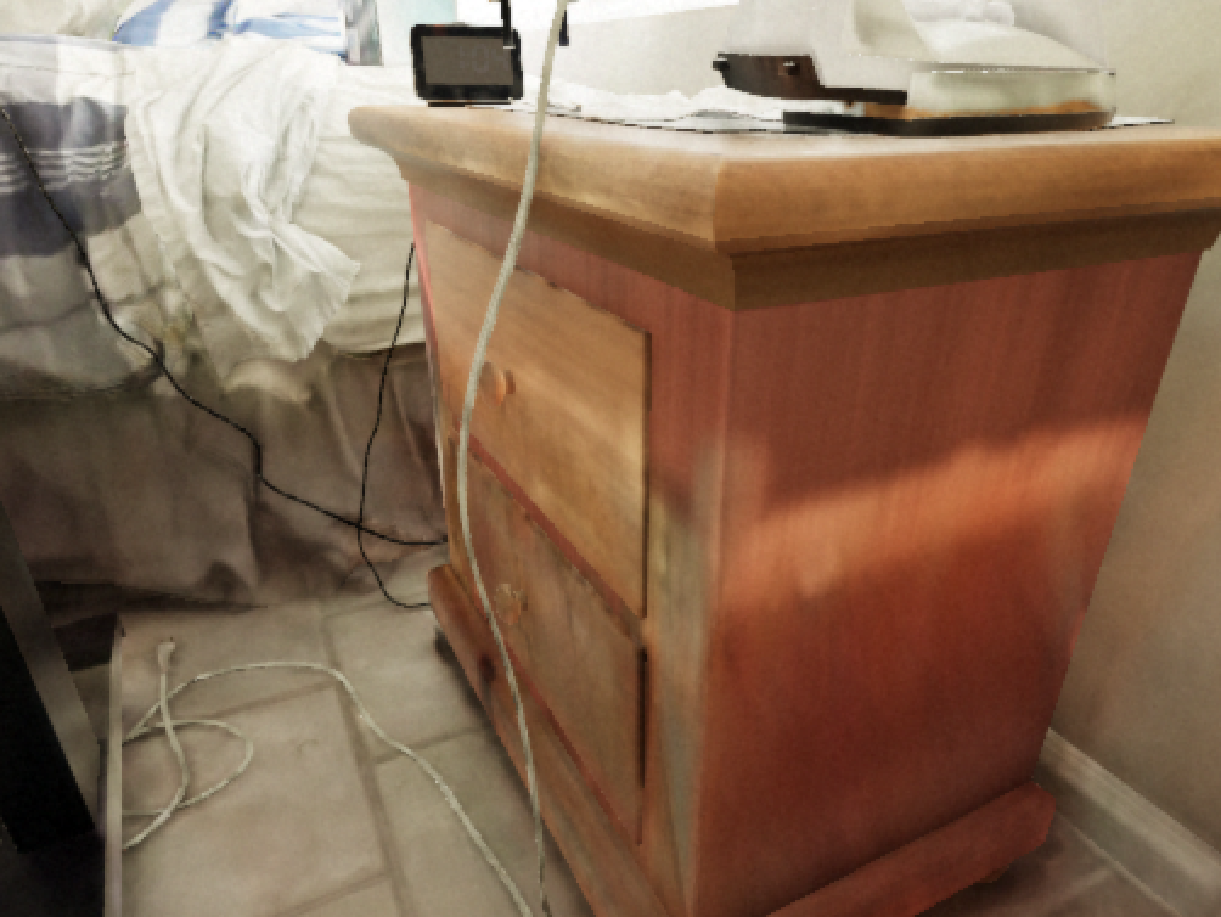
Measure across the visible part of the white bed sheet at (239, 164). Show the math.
Physical span ≈ 39.8 cm
Edges: (230, 37), (253, 357)
Span in pixels = √((253 - 230)² + (357 - 37)²) = 321 px
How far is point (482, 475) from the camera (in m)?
0.770
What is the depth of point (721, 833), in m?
0.520
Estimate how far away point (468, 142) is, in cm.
50.7
